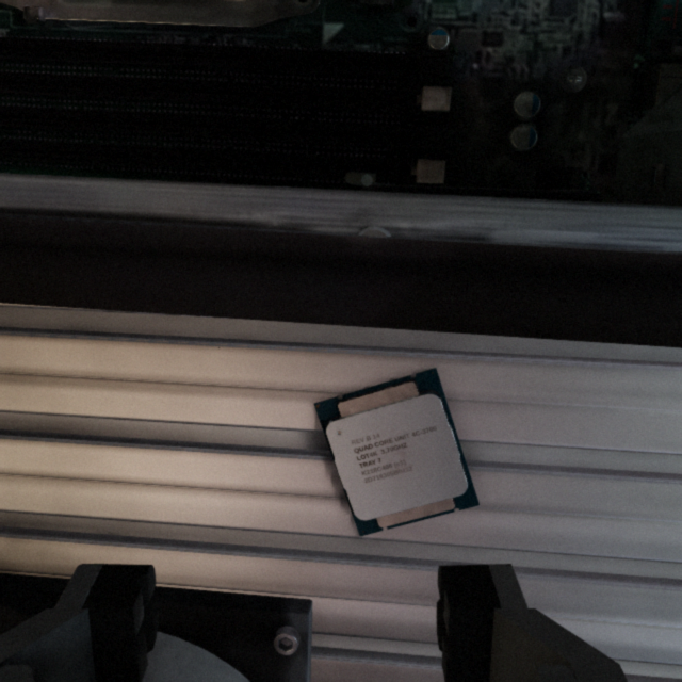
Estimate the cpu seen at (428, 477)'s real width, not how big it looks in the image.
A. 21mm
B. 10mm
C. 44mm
C
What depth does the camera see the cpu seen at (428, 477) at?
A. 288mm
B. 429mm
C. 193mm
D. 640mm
A
